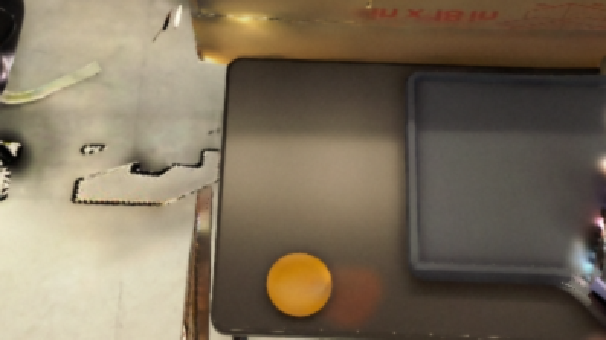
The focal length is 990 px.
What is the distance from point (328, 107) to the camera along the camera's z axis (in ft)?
4.353

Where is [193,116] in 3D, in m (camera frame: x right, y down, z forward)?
(-0.230, -0.112, 2.061)

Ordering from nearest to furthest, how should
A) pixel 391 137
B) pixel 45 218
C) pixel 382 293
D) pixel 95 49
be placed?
pixel 382 293
pixel 391 137
pixel 45 218
pixel 95 49

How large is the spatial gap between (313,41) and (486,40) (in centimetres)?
22.7

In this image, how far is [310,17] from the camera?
4.126ft

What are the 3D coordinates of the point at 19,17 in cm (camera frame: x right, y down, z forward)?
(-60.0, -32.3, 206.4)

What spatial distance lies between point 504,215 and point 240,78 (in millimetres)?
393

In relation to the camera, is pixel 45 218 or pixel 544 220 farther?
pixel 45 218

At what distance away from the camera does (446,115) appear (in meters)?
1.307

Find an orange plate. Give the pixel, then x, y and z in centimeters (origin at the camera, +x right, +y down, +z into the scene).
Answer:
(292,295), at (-1.3, 15.4, 122.1)

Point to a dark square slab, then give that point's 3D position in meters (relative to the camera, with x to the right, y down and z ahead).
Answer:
(538,198), at (0.297, 0.036, 1.264)

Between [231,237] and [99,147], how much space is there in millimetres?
853

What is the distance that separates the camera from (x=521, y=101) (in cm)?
131.8

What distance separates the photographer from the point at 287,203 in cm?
127.1

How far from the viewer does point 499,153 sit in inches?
50.68

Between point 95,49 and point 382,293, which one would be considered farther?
point 95,49

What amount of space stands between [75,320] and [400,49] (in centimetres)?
91.0

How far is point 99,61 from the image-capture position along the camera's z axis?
210.5cm

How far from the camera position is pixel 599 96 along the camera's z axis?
1324 millimetres
